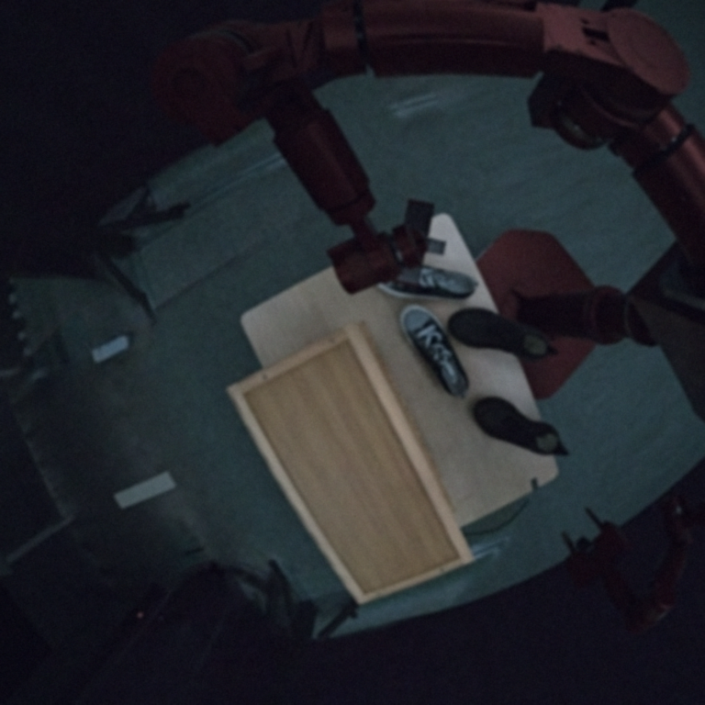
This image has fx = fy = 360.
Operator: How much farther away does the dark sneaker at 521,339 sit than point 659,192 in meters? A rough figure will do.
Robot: Taking point 659,192 as the reference, the dark sneaker at 521,339 is farther away by 0.58 metres.
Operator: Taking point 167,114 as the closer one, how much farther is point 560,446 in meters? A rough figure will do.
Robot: Point 560,446 sits deeper in the scene than point 167,114, by 0.64 metres.
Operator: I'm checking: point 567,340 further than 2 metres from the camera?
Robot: no
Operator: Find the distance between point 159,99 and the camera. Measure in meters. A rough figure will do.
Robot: Along the camera's viewing axis, point 159,99 is 0.18 metres out.
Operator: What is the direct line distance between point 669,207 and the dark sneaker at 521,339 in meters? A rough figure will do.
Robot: A straight line from point 669,207 to the dark sneaker at 521,339 would be 0.60 metres long.
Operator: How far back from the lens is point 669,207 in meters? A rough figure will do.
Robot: The camera sees point 669,207 at a depth of 0.23 metres.
